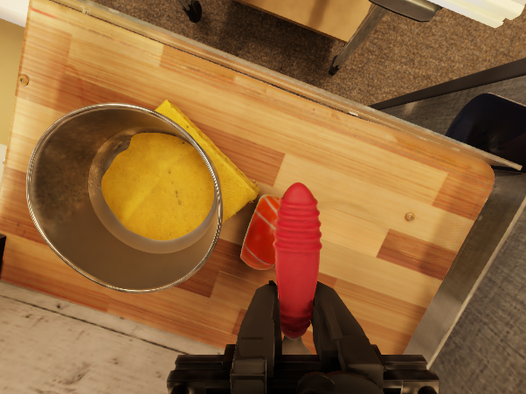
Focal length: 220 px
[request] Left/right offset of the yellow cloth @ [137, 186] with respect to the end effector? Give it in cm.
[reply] Left 12.0 centimetres.
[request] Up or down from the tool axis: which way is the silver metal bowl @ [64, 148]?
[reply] Up.
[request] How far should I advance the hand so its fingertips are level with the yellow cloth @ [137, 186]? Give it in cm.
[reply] Approximately 6.0 centimetres.
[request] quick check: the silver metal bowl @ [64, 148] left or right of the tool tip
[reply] Left.
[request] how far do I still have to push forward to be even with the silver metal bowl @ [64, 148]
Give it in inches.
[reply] Approximately 1.1 inches.
